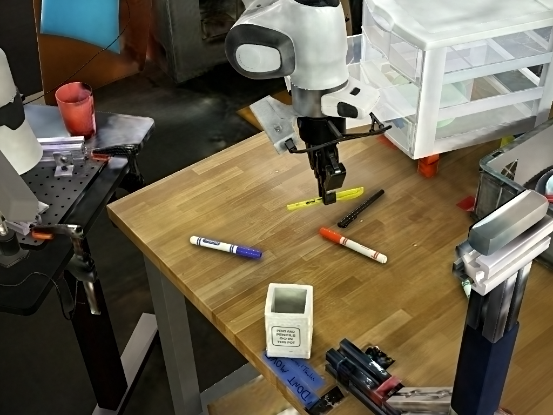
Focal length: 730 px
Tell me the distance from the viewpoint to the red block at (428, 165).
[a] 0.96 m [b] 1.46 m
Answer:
[b]
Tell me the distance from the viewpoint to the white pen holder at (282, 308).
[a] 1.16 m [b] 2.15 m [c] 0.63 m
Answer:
[a]
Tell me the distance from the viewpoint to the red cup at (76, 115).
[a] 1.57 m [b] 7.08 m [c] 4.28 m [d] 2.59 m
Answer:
[a]
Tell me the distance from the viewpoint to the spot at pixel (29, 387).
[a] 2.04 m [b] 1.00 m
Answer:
[a]
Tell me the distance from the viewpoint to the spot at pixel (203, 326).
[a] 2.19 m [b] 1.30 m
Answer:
[a]
